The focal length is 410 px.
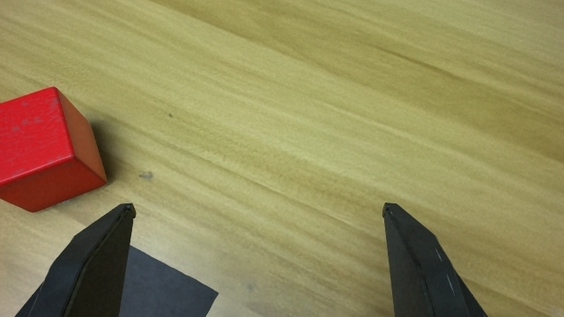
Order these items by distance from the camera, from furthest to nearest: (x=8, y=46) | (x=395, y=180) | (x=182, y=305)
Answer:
1. (x=8, y=46)
2. (x=395, y=180)
3. (x=182, y=305)

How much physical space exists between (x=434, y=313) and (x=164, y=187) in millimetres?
160

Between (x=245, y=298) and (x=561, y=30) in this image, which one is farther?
(x=561, y=30)

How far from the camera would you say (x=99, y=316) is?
0.340 feet

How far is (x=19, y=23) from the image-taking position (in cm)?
25.6

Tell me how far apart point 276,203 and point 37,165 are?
111 millimetres

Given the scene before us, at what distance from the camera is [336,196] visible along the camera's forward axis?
8.51 inches

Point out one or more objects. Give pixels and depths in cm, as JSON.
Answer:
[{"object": "red block", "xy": [65, 152], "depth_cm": 18.0}]

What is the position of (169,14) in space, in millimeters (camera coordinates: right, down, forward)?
(-71, -91, 259)

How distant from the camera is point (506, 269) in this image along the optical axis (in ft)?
0.667

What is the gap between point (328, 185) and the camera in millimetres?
218

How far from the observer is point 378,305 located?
0.644 ft

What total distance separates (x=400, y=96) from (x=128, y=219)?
0.172m

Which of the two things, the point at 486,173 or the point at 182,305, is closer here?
the point at 182,305

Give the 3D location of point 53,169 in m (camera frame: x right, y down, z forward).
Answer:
(-0.101, 0.005, 0.182)

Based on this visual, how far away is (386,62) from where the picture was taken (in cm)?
24.8

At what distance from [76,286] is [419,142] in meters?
0.186

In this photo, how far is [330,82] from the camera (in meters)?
0.242
